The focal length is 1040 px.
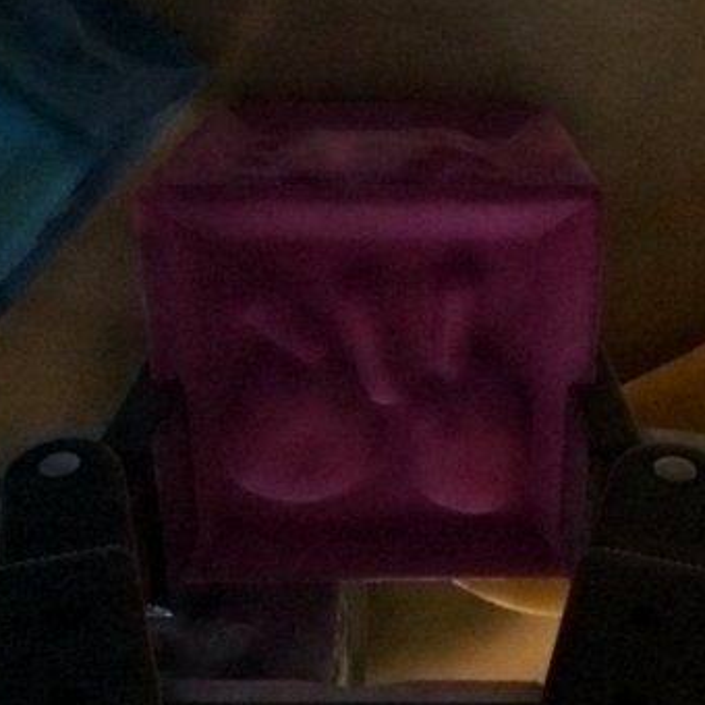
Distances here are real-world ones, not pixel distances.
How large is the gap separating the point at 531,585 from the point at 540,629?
0.045 metres

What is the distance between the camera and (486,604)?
20.5 cm

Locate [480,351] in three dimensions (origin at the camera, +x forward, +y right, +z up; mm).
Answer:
(129, 16, 0)

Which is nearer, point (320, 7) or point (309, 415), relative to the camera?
point (309, 415)

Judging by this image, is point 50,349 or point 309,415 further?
point 50,349

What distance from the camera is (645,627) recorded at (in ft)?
0.243

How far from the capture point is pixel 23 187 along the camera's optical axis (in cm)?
12.1

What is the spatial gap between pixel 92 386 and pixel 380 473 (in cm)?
7.4

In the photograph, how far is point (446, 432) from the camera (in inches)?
5.09

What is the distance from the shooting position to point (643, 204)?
171mm

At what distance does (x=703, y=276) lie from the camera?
17.6 cm

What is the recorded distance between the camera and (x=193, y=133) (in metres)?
0.144

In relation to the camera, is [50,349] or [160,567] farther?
[50,349]

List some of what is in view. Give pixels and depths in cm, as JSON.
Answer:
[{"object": "magenta block", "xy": [336, 347], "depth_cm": 12.9}]

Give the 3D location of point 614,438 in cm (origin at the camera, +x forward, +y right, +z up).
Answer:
(11.2, 2.9, -0.9)

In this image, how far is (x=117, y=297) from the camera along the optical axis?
0.598 ft

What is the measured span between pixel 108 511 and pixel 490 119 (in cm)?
9.4
